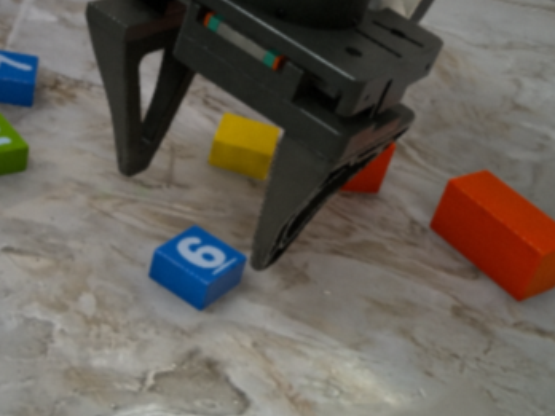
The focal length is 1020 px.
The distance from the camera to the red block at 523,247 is 18 in.
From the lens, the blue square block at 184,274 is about 16 in away.
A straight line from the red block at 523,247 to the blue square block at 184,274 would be 6 in long.
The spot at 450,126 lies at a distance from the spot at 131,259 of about 10 in.
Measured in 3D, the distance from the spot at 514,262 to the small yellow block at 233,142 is 5 in.
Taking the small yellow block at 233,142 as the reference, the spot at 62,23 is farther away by 4 in.
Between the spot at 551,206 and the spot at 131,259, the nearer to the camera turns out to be the spot at 131,259.
